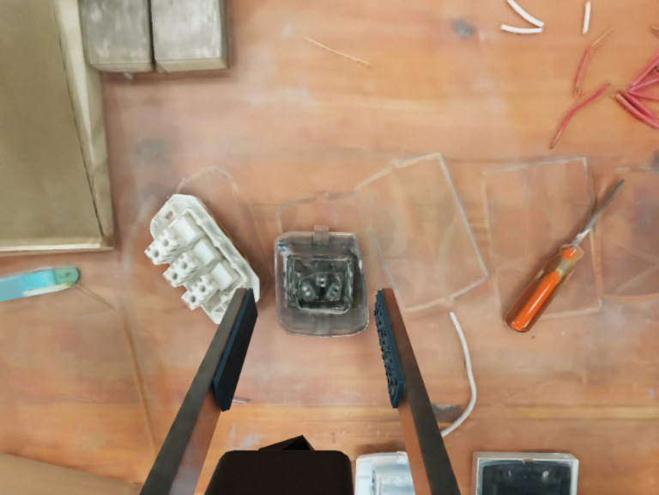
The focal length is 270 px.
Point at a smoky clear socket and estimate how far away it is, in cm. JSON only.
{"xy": [339, 292], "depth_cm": 19.0}
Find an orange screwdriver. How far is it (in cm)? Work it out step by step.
Location: (521, 315)
Opposite edges: (512, 329), (625, 179)
Span in pixels = √((625 - 512)² + (329 - 179)²) = 188 px
Physical span ≈ 14.8 cm
Distance = focal length × physical span / span in pixels = 270 × 14.8 / 188 = 21.3 cm
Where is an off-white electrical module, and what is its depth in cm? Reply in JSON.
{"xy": [185, 228], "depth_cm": 19.2}
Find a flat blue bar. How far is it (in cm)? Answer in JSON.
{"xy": [34, 287], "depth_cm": 21.5}
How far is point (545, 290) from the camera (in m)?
0.205
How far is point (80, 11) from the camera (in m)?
0.198
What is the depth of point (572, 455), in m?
0.223
